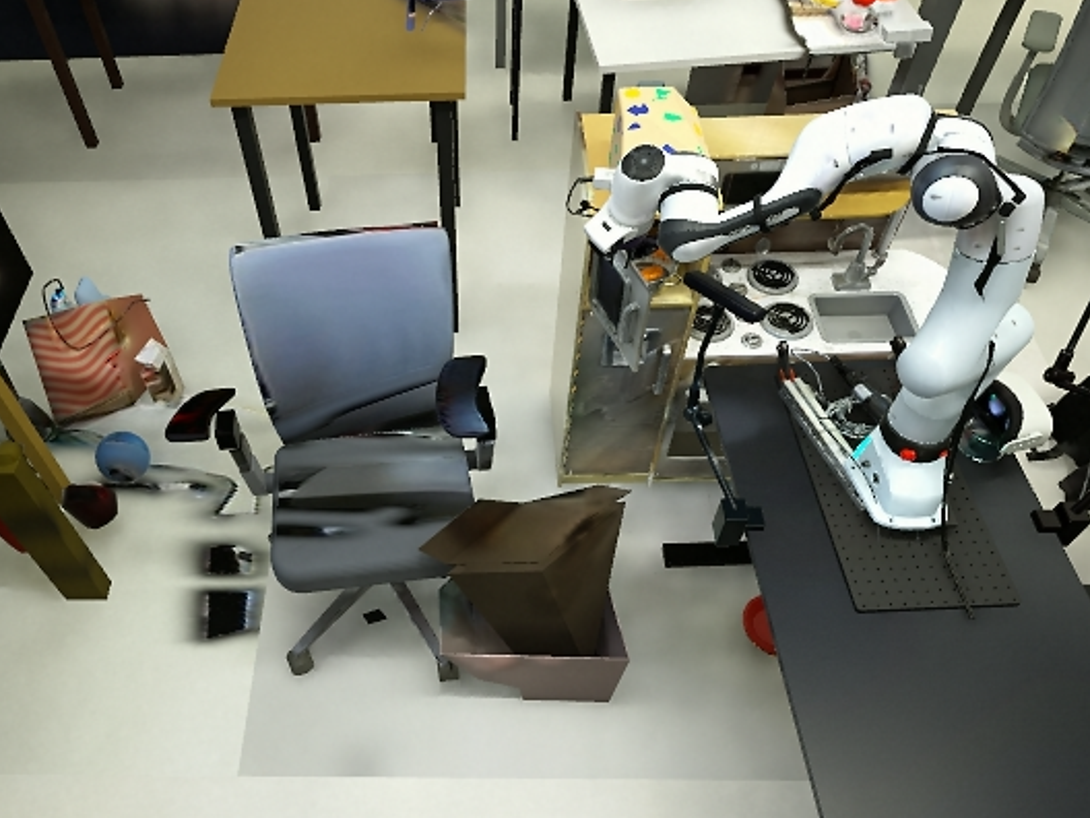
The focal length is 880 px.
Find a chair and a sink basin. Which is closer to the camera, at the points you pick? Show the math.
Chair: at (364, 358), depth: about 200.8 cm
Sink basin: at (878, 308), depth: about 235.8 cm
Compare the depths: 200.8 < 235.8
Closer to the camera: chair
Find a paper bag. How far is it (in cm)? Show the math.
Position in the image: (104, 358)
Opposite edges: (78, 281), (119, 408)
Size in pixels = sqrt((119 - 78)^2 + (408 - 281)^2) = 133 px
Actual size: about 43.0 cm
Distance from the camera = focal length * actual size / size in pixels = 880 * 43.0 / 133 = 284.5 cm
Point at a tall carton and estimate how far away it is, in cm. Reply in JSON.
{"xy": [543, 606], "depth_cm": 204.1}
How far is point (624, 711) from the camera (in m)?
2.277
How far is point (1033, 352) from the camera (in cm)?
293.9
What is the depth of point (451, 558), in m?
1.944
